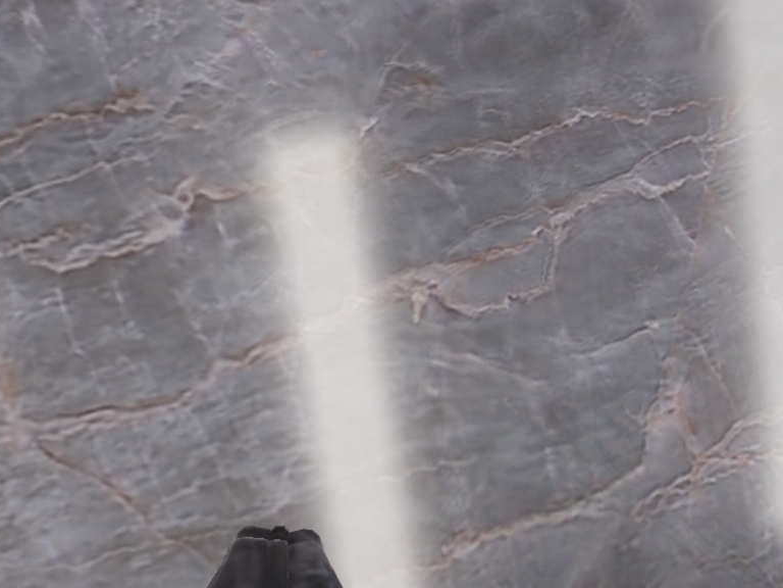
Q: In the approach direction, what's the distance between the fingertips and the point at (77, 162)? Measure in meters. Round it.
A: 0.15 meters
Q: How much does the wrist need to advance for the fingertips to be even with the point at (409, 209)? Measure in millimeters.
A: 148 millimeters
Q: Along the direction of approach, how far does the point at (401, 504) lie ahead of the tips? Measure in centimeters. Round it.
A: 10 centimeters
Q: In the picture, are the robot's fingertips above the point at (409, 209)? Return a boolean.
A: false
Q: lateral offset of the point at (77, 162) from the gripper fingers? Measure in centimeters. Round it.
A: left 6 centimeters
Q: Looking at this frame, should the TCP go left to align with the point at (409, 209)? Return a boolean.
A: false
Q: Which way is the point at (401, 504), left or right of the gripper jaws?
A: right
